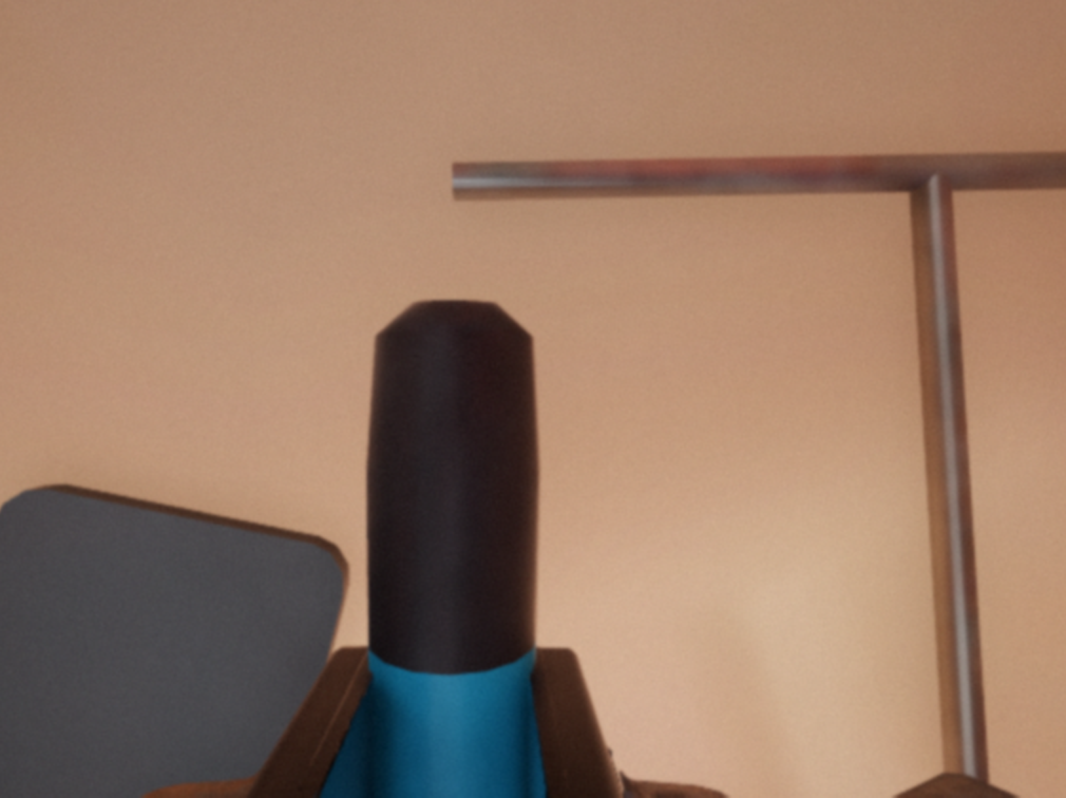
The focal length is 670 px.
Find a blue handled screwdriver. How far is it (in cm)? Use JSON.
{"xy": [436, 479], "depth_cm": 7.1}
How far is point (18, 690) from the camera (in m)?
0.121
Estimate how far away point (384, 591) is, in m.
0.073
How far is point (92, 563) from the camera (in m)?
0.122
